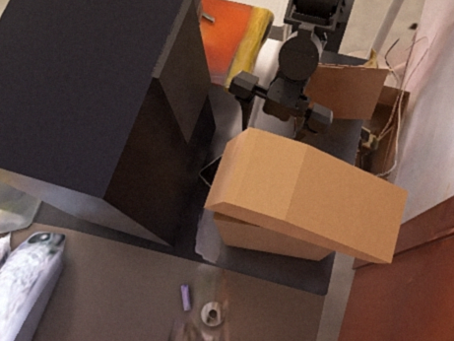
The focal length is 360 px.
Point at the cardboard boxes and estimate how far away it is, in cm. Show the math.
Position in the image: (295, 194)
Edge pixels: (219, 164), (400, 223)
Size in the image = √((400 - 219)² + (223 - 164)²) = 190 px
Physical size ≈ 27.2 cm
Depth = focal length · physical size / size in the image = 360 · 27.2 / 190 = 51.5 cm
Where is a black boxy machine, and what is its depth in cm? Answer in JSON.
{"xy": [50, 110], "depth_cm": 44.4}
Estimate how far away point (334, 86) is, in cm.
71.2
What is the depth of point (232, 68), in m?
0.74
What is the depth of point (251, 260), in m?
0.77
